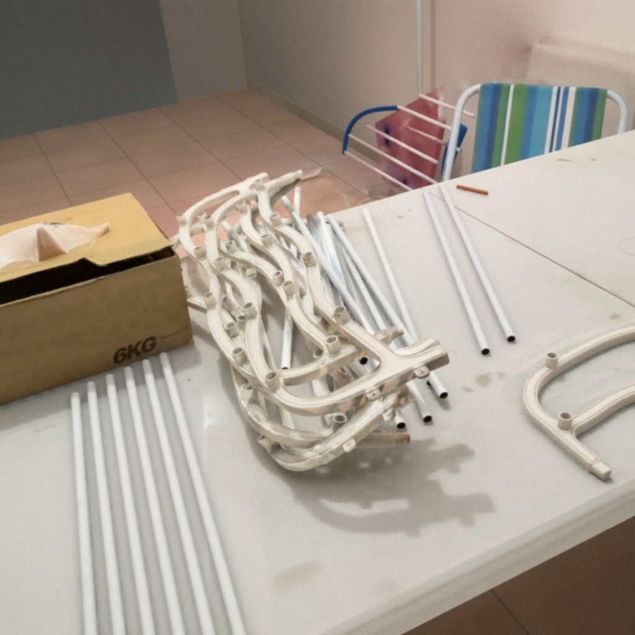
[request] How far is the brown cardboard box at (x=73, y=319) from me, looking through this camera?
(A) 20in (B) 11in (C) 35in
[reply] C
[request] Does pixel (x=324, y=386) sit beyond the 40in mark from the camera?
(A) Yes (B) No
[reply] B
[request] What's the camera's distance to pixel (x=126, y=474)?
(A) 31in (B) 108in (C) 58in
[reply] A
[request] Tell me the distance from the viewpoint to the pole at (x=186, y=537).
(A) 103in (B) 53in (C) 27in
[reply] C
